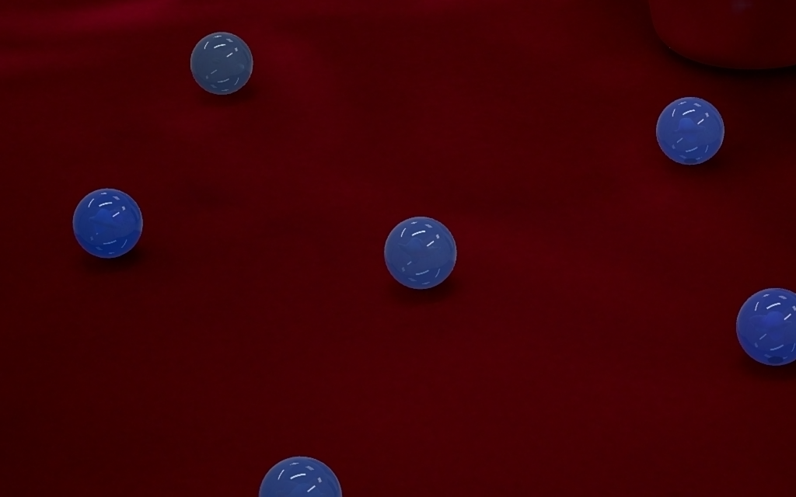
[request] What depth would a depth sensor at the camera report for the blue marble at (696, 136)? Don't use digits.
[reply] Fifty-nine centimetres
